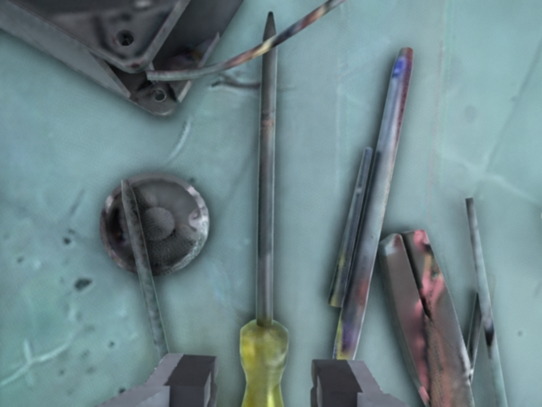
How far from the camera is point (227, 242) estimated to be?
0.369 ft

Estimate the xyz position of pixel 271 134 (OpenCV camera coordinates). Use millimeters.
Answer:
(0, -26, 105)

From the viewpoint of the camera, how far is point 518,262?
12.9 cm

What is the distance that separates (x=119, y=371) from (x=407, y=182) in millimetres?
139

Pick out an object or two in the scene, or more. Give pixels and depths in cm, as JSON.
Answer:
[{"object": "yellow screwdriver", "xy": [271, 358], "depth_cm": 9.3}, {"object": "long thin grey rod", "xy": [481, 291], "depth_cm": 11.7}, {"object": "pliers", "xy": [425, 307], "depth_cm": 11.3}]

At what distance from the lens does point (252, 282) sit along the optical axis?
0.113m

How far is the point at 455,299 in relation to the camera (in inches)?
4.87

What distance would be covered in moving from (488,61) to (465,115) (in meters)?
0.030

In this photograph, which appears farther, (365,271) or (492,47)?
(492,47)

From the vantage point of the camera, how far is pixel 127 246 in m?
0.102

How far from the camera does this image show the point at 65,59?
0.327 ft

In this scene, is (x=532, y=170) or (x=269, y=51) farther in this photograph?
(x=532, y=170)

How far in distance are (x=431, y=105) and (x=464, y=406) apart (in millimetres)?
125

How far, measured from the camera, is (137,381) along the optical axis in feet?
0.344

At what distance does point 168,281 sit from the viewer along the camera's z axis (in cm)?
10.9

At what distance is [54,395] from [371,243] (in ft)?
0.425

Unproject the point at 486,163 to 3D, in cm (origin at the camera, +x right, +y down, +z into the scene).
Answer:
(10.0, -1.9, 13.0)
